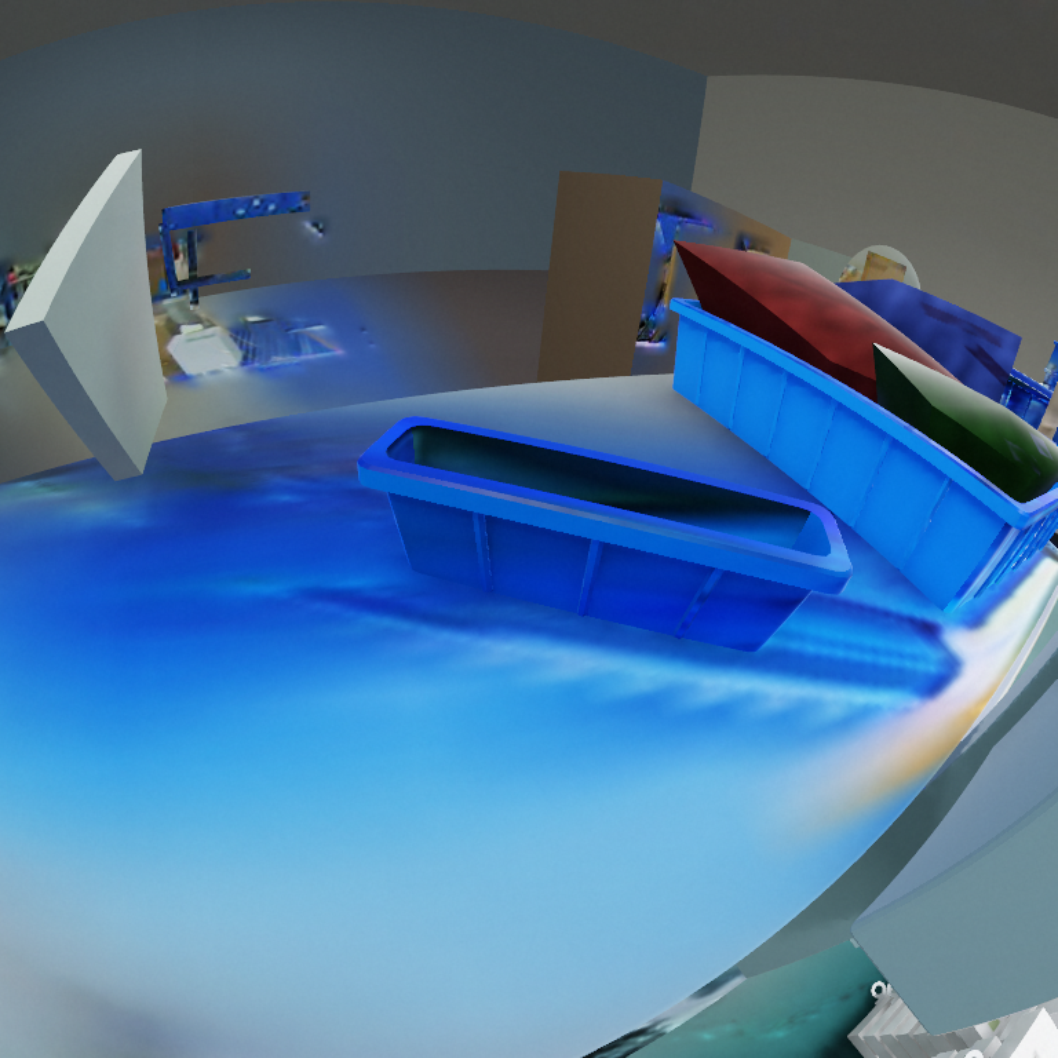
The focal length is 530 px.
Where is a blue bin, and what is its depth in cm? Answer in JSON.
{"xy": [532, 504], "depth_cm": 13.5}
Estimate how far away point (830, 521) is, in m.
0.142
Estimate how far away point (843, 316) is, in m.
0.240
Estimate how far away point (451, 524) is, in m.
0.154
